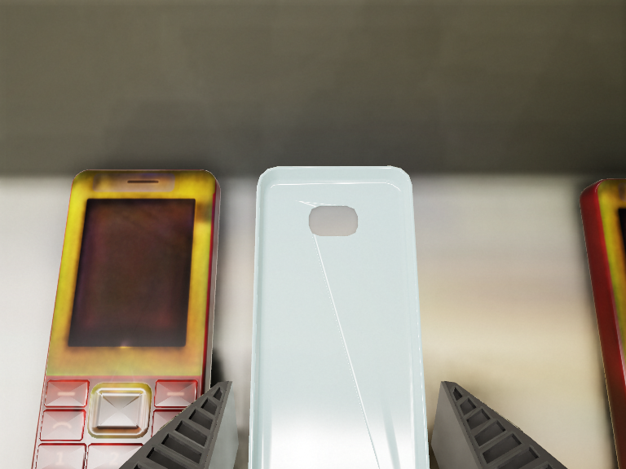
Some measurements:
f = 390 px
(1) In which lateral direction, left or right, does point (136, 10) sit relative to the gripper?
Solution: left
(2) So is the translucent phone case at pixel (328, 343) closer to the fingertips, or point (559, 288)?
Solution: the translucent phone case at pixel (328, 343)
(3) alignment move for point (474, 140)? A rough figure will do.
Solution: right: 6 centimetres; up: 8 centimetres
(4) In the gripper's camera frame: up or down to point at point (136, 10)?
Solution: up
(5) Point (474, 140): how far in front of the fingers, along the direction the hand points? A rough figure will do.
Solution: ~7 centimetres
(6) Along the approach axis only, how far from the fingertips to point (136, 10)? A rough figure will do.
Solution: ~11 centimetres
